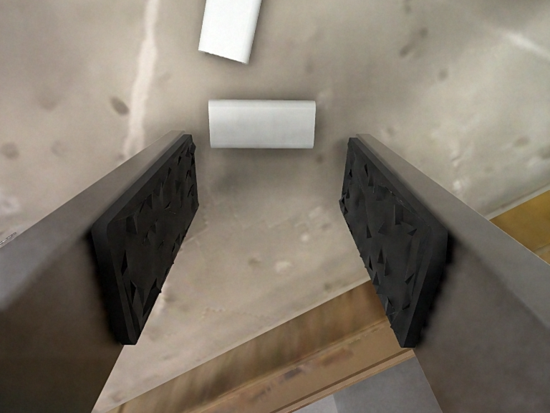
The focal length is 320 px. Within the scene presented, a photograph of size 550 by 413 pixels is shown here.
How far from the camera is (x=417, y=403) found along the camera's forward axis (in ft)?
1.053

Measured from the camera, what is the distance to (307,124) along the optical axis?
9.7cm

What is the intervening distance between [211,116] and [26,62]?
54 millimetres

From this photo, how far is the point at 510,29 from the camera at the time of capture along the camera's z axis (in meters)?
0.098

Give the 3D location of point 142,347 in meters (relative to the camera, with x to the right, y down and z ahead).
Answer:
(-0.052, 0.055, 0.126)

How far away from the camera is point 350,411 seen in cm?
36.5

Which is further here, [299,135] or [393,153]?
[299,135]

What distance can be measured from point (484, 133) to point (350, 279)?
6.8 centimetres

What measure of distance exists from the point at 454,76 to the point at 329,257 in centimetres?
7.2

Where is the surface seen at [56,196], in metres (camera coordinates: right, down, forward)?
(-0.071, -0.003, 0.105)

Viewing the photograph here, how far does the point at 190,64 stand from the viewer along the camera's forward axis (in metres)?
0.095

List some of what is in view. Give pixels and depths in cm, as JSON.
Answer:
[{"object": "white rectangular block", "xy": [258, 120], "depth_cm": 9.6}]

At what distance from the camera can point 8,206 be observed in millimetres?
105

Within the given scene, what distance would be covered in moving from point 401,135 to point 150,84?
0.080 metres

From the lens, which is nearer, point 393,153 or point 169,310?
point 393,153

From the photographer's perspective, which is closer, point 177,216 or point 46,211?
point 177,216

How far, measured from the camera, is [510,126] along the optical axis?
0.107m

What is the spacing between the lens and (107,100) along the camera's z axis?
97 millimetres
